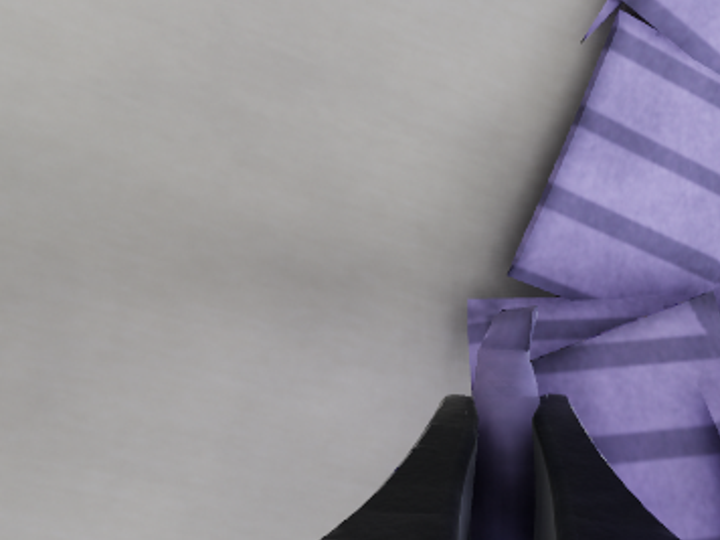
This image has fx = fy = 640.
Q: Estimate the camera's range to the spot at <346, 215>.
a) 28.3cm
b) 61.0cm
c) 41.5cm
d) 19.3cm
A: d
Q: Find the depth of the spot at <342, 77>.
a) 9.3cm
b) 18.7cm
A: b
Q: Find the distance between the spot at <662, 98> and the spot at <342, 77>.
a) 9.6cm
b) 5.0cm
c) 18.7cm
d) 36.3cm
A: a
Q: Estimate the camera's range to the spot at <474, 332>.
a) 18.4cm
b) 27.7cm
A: a
